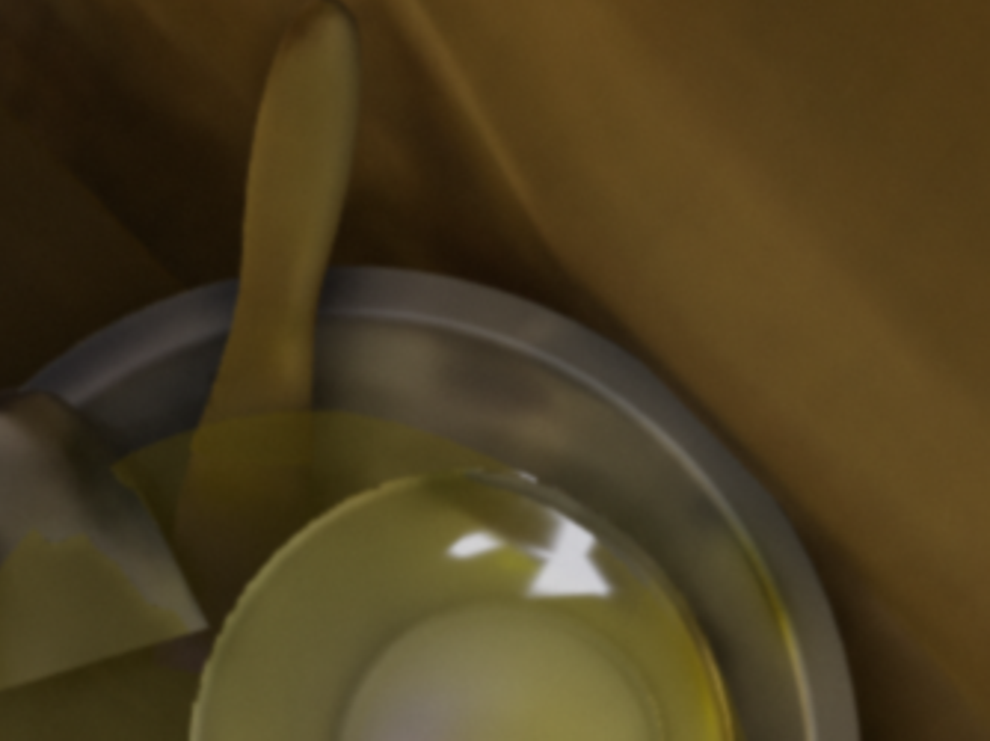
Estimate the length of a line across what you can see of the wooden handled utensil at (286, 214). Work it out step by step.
Actual span ≈ 1.7 cm
Opposite edges: (246, 207), (337, 225)
Span in pixels = √((337 - 246)² + (225 - 207)²) = 93 px
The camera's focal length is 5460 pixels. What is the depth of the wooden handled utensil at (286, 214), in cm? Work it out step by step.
Distance from the camera = focal length · actual span / span in pixels = 5460 · 1.7 / 93 = 99.8 cm
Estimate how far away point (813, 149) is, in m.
0.869
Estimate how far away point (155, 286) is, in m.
1.057
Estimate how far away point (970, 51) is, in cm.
79.5
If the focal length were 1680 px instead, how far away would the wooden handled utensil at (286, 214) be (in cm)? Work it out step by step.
Distance from the camera = focal length · actual span / span in pixels = 1680 · 1.7 / 93 = 30.7 cm
